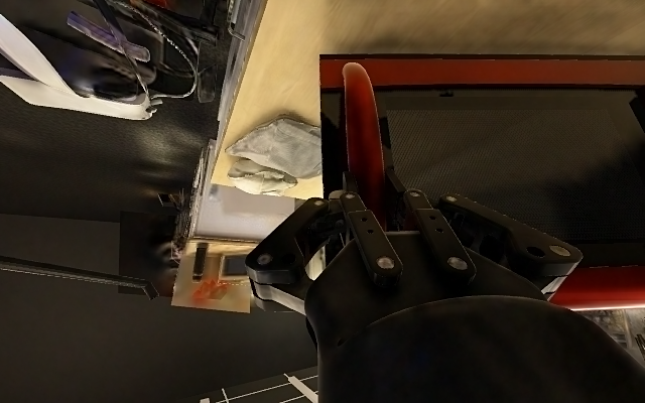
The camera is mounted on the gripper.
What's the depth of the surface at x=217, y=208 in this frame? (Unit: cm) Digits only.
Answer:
157.8
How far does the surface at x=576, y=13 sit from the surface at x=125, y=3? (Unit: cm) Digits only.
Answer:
53.4
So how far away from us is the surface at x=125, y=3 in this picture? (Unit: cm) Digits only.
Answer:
29.2
